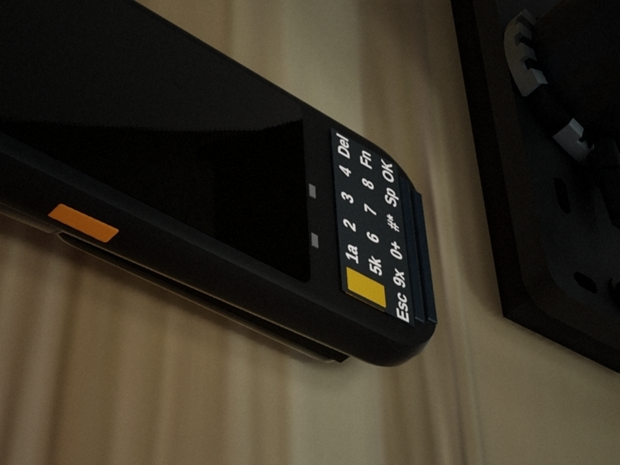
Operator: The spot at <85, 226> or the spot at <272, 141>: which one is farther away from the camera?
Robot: the spot at <272, 141>
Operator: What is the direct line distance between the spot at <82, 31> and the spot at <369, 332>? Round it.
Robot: 10 cm
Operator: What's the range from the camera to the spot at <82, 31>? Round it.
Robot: 32 cm
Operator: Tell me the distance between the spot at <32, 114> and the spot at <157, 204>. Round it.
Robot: 3 cm
